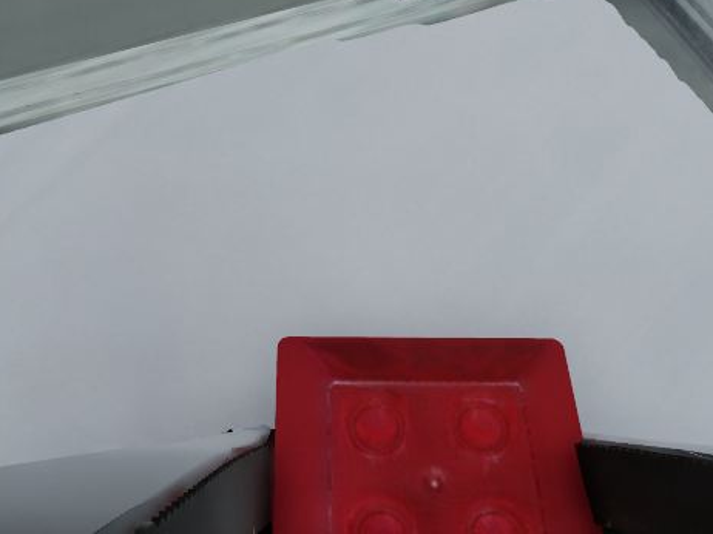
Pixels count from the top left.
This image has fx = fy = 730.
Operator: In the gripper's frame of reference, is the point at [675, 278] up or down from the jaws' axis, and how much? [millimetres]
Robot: up by 15 mm
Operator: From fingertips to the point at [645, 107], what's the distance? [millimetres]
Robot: 110 mm
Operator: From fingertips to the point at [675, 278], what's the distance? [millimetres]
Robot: 75 mm
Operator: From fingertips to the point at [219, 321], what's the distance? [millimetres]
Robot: 49 mm
